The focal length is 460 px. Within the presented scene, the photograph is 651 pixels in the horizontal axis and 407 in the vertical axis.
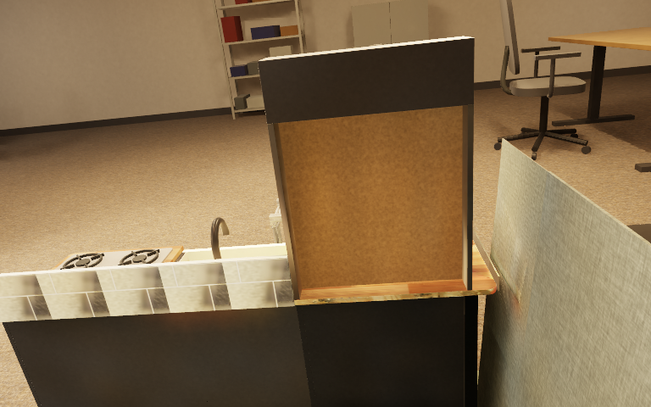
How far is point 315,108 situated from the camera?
0.763 metres

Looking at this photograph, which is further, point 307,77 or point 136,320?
point 136,320

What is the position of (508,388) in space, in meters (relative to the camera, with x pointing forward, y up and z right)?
(0.940, -0.377, 0.372)

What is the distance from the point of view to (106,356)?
997 millimetres

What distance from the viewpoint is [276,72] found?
74.6cm

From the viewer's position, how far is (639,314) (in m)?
0.503

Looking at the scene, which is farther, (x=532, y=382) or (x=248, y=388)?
(x=248, y=388)

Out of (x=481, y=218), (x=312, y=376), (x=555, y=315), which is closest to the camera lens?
(x=555, y=315)

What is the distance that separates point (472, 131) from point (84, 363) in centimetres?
93.4

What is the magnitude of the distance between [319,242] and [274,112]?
27.2 centimetres

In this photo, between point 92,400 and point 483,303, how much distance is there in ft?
4.260

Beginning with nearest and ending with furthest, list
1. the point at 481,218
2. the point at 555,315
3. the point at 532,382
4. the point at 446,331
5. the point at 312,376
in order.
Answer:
the point at 555,315, the point at 532,382, the point at 446,331, the point at 312,376, the point at 481,218

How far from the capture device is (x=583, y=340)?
0.627 metres

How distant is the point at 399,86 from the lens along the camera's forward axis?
0.742m

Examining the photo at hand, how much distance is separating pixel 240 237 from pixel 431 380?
5.543 ft

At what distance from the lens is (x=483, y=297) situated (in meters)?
1.745

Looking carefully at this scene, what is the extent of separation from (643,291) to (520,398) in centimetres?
46.4

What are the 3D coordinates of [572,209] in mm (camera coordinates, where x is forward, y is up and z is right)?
(648, -9, 347)

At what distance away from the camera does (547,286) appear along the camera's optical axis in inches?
29.11

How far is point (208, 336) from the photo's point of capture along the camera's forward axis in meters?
0.960

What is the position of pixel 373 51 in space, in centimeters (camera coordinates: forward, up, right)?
(72.4, 23.9, 7.5)

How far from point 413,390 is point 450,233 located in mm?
357

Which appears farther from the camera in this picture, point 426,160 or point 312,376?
point 312,376
